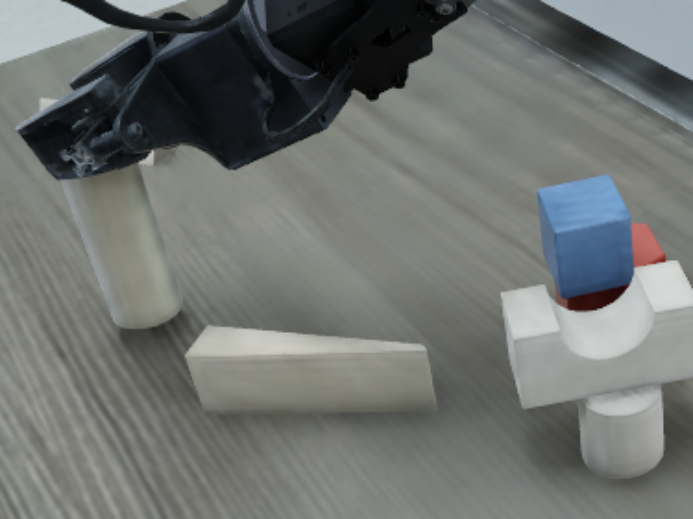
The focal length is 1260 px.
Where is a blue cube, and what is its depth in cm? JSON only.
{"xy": [586, 242], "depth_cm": 43.7}
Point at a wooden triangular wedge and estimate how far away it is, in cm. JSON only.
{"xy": [350, 381], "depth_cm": 46.6}
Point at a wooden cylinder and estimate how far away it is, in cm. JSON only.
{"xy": [631, 451], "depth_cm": 42.5}
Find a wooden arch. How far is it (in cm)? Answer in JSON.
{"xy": [590, 348], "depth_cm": 41.7}
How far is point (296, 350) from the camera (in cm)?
46.1
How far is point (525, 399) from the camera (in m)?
0.418
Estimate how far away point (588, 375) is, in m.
0.416
